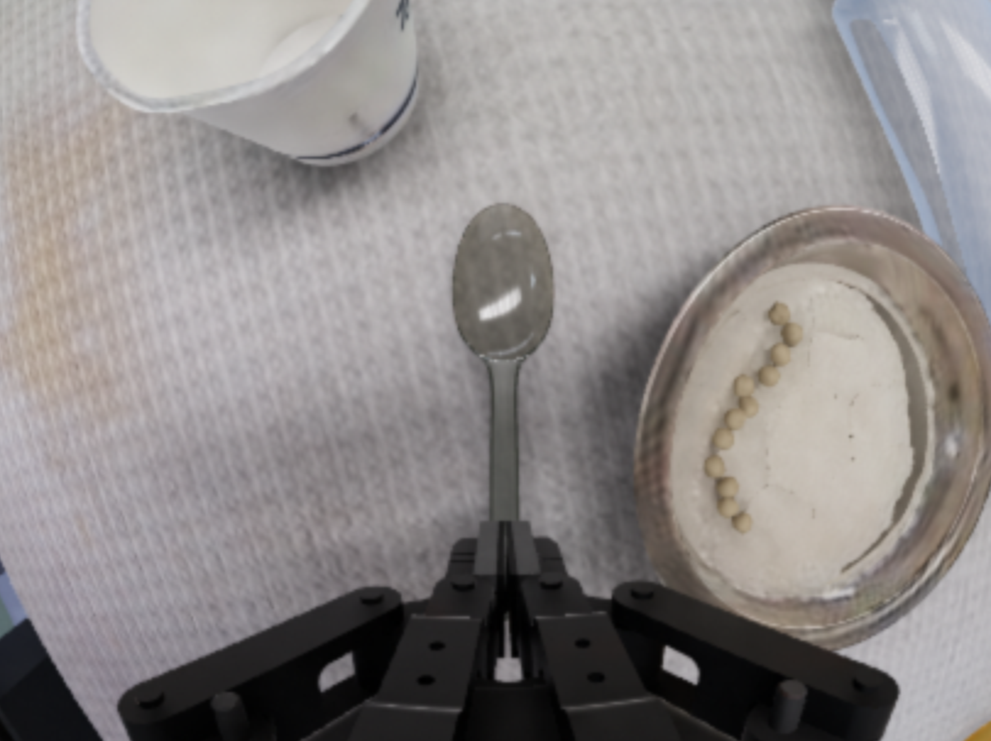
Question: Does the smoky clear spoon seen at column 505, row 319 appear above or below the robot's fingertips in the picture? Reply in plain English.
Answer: In the picture, the smoky clear spoon seen at column 505, row 319 is above the robot's fingertips.

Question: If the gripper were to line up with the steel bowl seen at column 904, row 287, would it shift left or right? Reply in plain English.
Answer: Relative to my fingers, the steel bowl seen at column 904, row 287 is on my right.

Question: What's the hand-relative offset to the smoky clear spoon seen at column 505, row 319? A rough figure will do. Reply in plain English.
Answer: For the jaws to reach the smoky clear spoon seen at column 505, row 319, they need to travel 0 cm right, 6 cm up and 3 cm forward.

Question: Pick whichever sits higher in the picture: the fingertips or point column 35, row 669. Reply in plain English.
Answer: The fingertips are higher in the picture.

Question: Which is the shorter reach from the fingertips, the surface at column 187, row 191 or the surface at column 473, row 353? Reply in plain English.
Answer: For the surface at column 187, row 191 versus the surface at column 473, row 353, the item nearer the tool tip is the surface at column 473, row 353.

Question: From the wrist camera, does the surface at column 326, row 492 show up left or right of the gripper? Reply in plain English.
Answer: To line up with the surface at column 326, row 492, the gripper must shift left.

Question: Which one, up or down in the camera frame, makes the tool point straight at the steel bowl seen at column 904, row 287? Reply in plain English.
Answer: To point straight at the steel bowl seen at column 904, row 287, the robot's hand shifts in its camera picture up.

